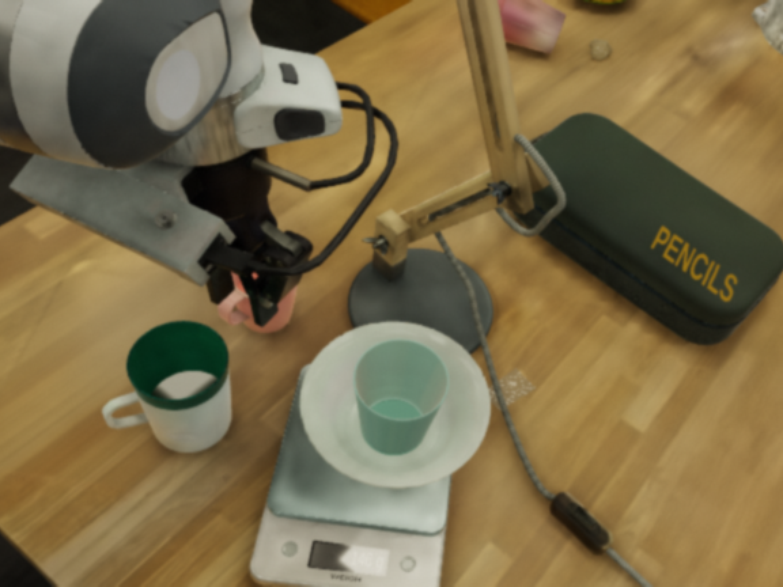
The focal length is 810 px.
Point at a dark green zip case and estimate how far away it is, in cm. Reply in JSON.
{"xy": [677, 223], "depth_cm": 87.6}
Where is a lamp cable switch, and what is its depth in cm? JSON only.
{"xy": [566, 504], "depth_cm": 71.3}
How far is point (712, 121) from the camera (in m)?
1.123
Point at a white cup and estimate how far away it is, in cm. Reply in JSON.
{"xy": [159, 375], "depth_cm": 68.9}
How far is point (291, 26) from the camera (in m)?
2.214
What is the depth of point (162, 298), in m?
0.781
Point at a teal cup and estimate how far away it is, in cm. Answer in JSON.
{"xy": [389, 389], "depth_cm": 71.4}
